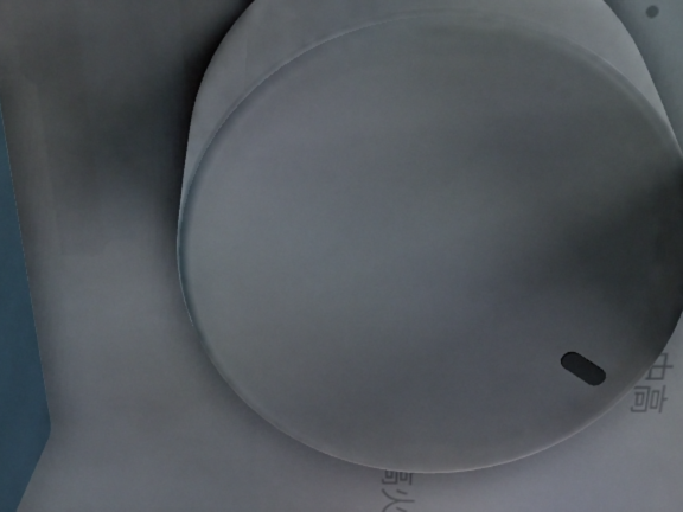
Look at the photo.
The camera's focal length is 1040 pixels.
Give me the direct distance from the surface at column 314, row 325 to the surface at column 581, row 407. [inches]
0.8 in or so.

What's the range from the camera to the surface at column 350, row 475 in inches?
I'd estimate 4.0 in.

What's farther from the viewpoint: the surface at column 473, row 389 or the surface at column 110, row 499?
It would be the surface at column 110, row 499.

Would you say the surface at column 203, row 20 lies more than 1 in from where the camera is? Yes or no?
Yes

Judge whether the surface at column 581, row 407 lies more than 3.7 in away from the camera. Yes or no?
No

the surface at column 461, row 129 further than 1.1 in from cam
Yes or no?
Yes

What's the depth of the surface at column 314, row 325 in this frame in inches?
Around 2.9 in.

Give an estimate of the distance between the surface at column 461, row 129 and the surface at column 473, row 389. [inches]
I'd say 0.8 in.

